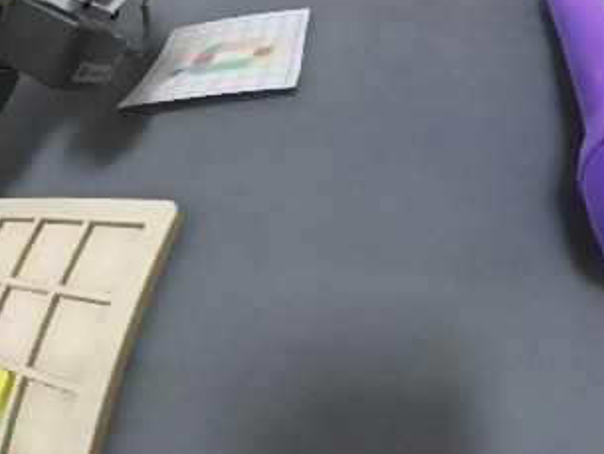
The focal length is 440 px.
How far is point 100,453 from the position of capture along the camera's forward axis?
105 mm

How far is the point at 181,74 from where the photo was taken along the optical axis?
0.692 feet

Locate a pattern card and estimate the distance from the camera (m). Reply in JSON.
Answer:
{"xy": [262, 48], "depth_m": 0.214}

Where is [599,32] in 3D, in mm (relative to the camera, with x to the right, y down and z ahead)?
(114, -86, 141)

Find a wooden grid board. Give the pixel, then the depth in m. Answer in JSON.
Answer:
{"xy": [62, 302], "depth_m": 0.137}

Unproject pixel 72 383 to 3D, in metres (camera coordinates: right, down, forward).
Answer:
(-0.070, 0.042, 0.114)

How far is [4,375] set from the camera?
118 mm

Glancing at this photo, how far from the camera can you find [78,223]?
0.156 m

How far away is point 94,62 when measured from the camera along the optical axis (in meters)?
0.145

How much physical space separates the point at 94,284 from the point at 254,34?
0.153 m

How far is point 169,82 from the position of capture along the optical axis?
207 millimetres

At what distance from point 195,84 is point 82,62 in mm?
69

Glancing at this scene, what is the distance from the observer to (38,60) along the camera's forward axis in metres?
0.128

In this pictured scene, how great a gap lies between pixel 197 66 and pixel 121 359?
0.151m

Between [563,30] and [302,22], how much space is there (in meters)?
0.132

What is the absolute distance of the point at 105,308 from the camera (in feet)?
0.432

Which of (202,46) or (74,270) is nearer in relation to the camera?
(74,270)
